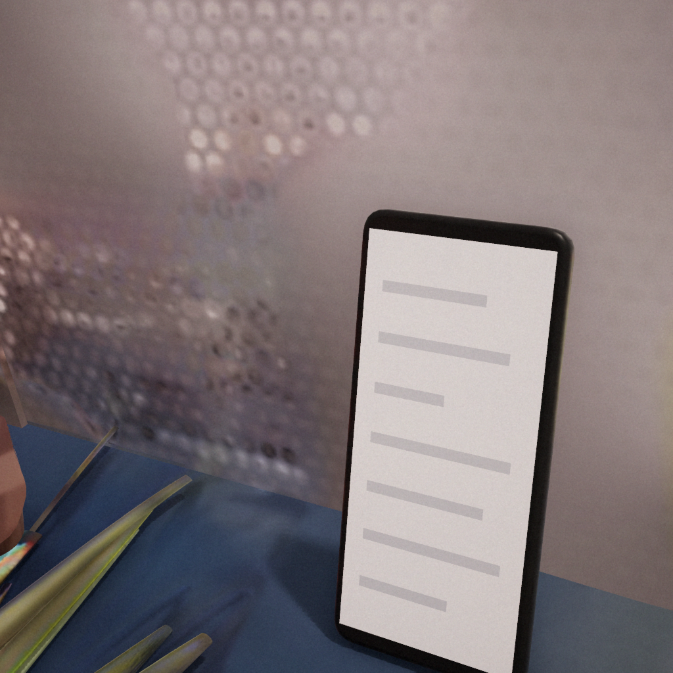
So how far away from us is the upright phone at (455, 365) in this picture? ~14.7 inches
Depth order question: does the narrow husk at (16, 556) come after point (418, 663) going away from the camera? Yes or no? yes
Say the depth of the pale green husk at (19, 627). ~16.8 inches
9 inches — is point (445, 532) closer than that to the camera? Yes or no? no
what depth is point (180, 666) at ~15.7 inches
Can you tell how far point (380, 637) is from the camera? ~15.9 inches
